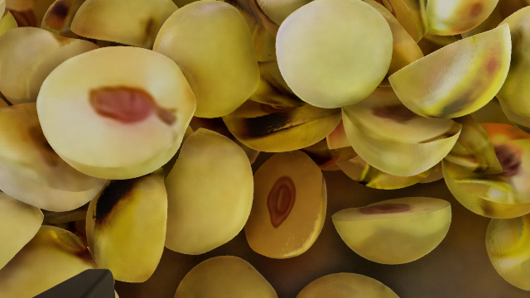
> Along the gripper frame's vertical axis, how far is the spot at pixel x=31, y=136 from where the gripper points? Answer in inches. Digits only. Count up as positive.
-1.1
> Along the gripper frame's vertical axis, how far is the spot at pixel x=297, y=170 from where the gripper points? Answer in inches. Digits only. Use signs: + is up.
-2.4
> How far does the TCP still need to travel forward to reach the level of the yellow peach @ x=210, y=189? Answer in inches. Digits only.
8.0
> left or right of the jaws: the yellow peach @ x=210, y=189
left
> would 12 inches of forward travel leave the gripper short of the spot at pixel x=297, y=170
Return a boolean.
false
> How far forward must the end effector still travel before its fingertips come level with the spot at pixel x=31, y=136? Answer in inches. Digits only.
7.9
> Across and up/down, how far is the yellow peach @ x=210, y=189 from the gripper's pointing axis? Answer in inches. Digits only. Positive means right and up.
(-1.8, -2.3)
